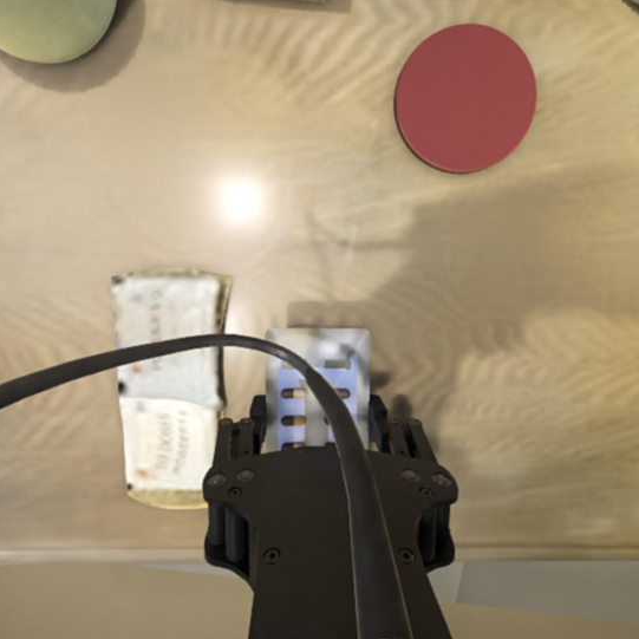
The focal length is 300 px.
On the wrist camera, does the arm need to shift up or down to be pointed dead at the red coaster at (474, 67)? Up
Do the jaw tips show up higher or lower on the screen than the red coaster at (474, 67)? Lower
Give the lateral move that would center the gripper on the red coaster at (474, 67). Right: 9.8 cm
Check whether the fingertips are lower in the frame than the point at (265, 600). No
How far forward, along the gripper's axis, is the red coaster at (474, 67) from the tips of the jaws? 3.1 cm
